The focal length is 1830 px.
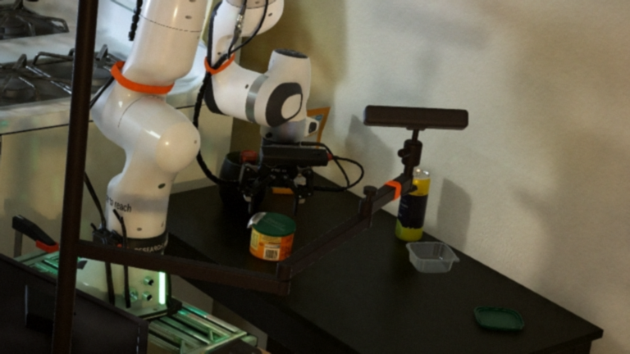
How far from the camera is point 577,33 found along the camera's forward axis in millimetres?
3481

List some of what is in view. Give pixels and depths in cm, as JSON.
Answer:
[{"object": "almond can", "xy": [262, 248], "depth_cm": 365.1}, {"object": "green round lid", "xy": [285, 229], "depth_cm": 365.5}, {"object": "clear plastic container", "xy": [429, 252], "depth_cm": 375.7}]

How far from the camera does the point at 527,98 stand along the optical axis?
3604 millimetres

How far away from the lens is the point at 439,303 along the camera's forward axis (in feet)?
11.710

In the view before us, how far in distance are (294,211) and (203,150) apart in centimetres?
47.2

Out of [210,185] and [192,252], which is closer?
[192,252]

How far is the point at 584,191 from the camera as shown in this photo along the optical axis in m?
3.531

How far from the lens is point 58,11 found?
4.416 meters

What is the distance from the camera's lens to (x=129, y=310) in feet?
10.727

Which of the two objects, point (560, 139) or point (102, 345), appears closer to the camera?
point (102, 345)

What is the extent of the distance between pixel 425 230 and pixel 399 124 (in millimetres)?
930

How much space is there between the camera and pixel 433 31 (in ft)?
12.378

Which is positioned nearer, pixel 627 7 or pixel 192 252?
pixel 627 7

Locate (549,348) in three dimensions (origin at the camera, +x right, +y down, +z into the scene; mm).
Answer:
(442, 324, 3451)

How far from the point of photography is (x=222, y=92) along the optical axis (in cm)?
350.4

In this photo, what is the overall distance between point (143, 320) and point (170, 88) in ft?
1.460

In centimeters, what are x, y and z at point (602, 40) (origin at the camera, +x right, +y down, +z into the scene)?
(54.0, -25.7, 343.7)

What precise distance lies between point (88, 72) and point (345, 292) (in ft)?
3.461
